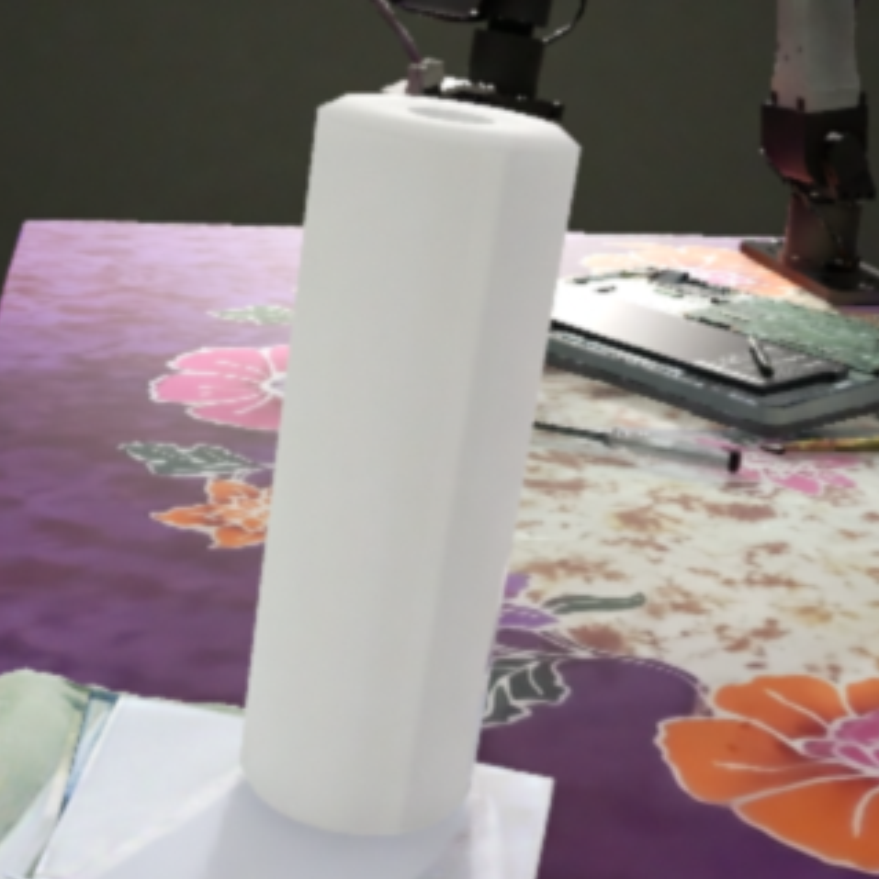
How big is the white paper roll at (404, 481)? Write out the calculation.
Actual span ≈ 22.0 cm
Edges: (360, 834), (452, 101)
Apparent span = √((452 - 360)² + (834 - 101)²) = 739 px
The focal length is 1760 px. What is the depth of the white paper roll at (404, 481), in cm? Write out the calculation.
Distance from the camera = focal length × actual span / apparent span = 1760 × 22.0 / 739 = 52.4 cm
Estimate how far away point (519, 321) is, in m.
0.50
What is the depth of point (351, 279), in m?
0.49
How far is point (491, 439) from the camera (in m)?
0.51
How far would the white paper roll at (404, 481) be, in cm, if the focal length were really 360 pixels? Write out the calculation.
Distance from the camera = focal length × actual span / apparent span = 360 × 22.0 / 739 = 10.7 cm
